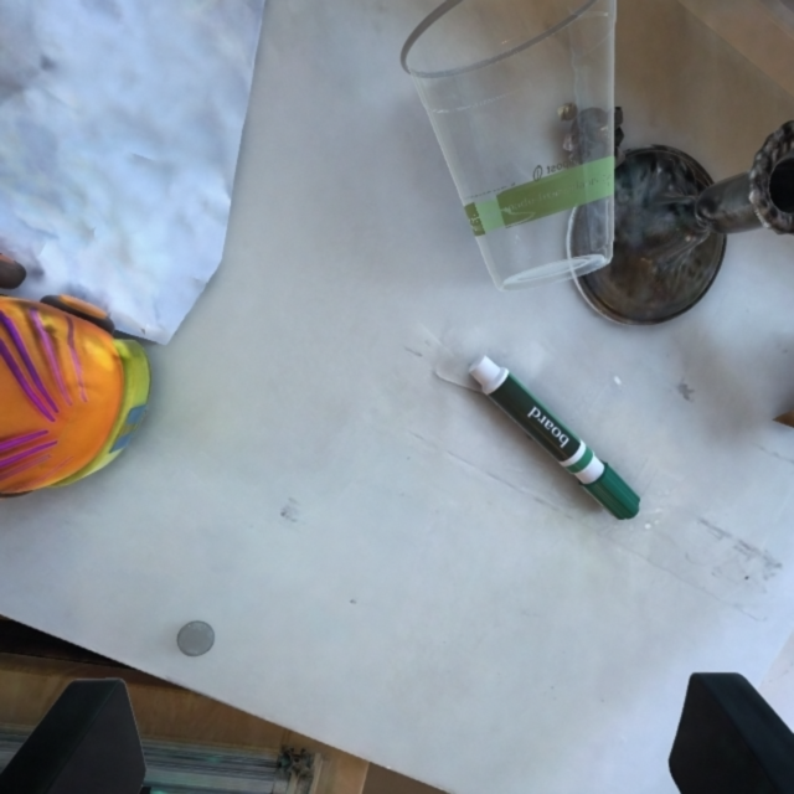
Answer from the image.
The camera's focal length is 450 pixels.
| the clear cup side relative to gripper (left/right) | Right |
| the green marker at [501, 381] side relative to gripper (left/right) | Right |
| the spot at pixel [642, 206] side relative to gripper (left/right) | Right |
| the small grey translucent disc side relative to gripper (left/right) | Left |
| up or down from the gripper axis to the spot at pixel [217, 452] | Down |
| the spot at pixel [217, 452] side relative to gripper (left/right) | Left |
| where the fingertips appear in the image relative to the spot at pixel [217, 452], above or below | Below |
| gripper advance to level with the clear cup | 13.0 cm |
